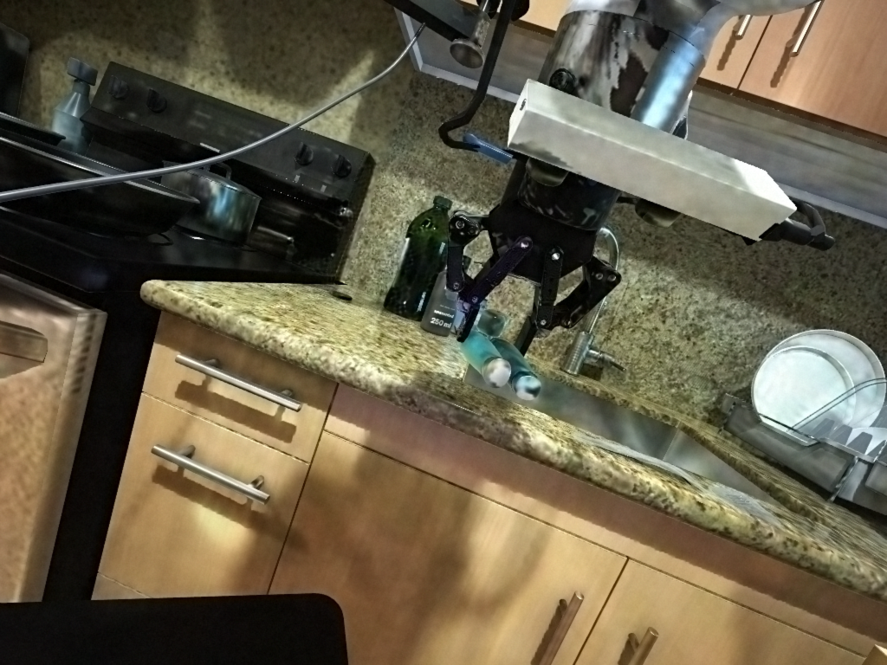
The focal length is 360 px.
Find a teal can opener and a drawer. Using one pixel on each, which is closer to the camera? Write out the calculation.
Teal can opener: pixel (500, 364), depth ≈ 22.7 cm
Drawer: pixel (212, 539), depth ≈ 50.6 cm
Depths: 22.7 < 50.6
Closer: teal can opener
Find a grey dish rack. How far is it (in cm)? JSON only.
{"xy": [854, 486], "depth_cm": 57.8}
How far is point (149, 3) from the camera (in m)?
1.01
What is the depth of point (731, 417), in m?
0.84
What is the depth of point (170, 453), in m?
0.46
